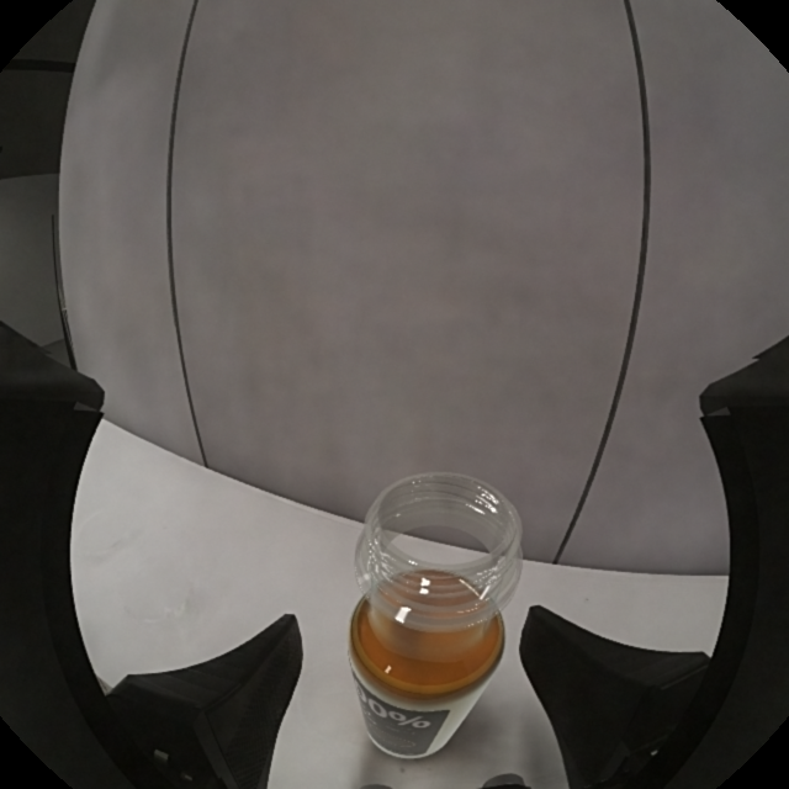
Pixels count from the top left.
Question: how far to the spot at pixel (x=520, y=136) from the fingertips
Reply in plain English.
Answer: 10.0 in.

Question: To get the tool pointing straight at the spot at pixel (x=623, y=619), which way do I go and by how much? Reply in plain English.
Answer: 6.9 in right and 3.4 in down should do it.

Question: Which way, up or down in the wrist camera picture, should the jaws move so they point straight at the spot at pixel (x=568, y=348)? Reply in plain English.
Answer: Should be up.

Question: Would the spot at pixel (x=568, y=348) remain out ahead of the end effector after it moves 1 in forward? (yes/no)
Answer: Yes.

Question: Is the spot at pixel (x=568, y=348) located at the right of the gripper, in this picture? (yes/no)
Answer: Yes.

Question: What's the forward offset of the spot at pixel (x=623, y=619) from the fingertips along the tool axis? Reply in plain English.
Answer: 3.9 in in the pointing direction.

